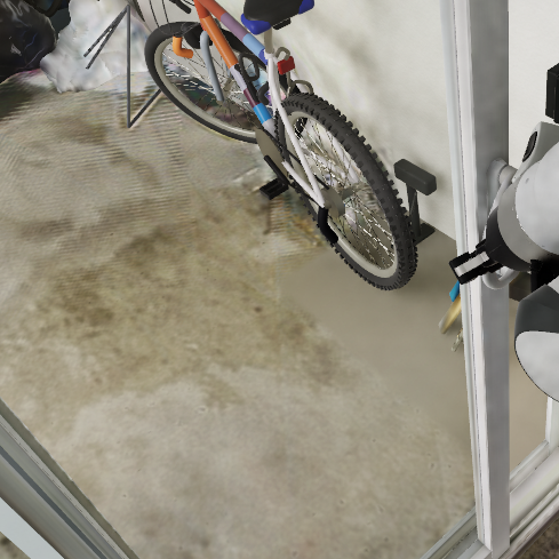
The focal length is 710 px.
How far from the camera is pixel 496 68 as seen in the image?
2.260 feet

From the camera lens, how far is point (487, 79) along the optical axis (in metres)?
0.69

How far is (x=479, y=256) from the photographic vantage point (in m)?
0.69

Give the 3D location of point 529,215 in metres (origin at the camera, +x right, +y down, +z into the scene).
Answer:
(0.208, -0.053, 0.559)

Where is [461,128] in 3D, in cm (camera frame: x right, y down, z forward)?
(19.6, -16.1, 73.1)

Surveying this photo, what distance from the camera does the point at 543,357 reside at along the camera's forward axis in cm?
48.1

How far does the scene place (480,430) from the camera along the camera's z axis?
1.12 meters

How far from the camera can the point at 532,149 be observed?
1.996 feet

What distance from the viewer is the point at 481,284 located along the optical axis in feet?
2.88

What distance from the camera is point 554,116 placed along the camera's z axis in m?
0.96

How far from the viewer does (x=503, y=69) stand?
69.6 centimetres
